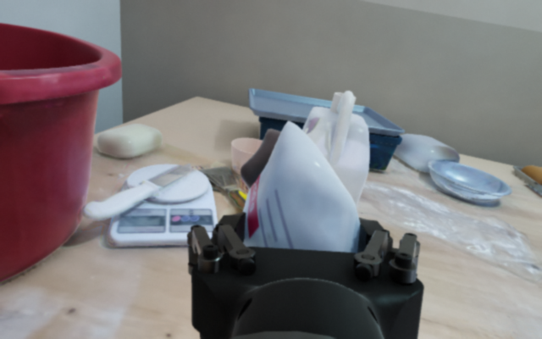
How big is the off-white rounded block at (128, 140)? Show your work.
True span ≈ 14.6 cm
Edges: (98, 149), (160, 132)
Span in pixels = sqrt((160 - 98)^2 + (149 - 132)^2) = 64 px
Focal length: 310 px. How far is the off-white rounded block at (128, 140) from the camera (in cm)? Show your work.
Depth = focal length * true span / span in pixels = 310 * 14.6 / 64 = 70.7 cm
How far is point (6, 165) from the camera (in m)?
0.300
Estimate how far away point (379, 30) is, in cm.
116.5
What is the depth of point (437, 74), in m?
1.181
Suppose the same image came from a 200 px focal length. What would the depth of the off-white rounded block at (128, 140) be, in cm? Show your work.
Depth = focal length * true span / span in pixels = 200 * 14.6 / 64 = 45.6 cm
